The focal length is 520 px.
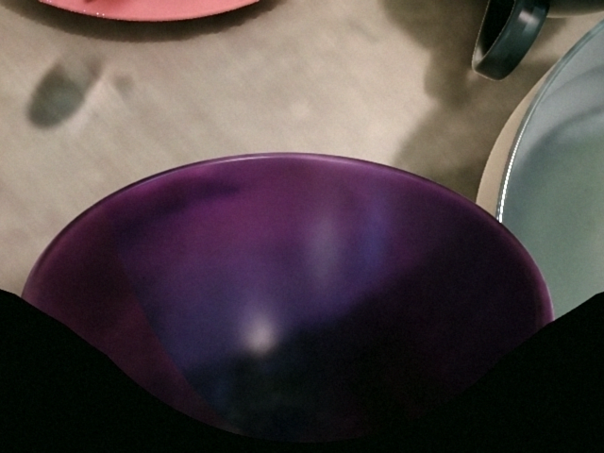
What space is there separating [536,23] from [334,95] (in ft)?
0.274

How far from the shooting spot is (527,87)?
23.6 cm

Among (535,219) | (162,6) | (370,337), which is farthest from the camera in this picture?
(535,219)

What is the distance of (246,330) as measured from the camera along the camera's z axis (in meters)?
0.155

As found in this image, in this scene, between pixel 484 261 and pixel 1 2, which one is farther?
pixel 1 2

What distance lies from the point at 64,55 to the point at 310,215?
0.457 feet

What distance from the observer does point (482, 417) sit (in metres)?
0.016

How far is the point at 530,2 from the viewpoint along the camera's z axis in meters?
0.181

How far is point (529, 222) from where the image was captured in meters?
0.224

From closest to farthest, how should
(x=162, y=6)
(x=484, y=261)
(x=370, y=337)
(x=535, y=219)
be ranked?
(x=484, y=261) → (x=370, y=337) → (x=162, y=6) → (x=535, y=219)

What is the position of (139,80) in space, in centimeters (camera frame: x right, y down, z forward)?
(-6.9, -6.2, 22.0)

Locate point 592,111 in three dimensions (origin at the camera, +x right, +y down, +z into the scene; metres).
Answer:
(0.124, -0.049, 0.221)

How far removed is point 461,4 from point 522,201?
9.3 cm

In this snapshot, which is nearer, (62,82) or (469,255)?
(469,255)

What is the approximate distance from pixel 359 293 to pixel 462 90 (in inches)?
5.01

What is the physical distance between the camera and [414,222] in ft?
0.453

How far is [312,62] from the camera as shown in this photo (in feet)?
0.745

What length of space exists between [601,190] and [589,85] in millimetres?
50

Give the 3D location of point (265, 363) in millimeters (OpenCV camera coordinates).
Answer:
(-11, 41, 155)

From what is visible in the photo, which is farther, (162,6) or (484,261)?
(162,6)

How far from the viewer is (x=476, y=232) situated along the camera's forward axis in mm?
122

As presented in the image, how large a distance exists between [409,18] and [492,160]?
0.092 m

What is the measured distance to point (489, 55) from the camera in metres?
0.191
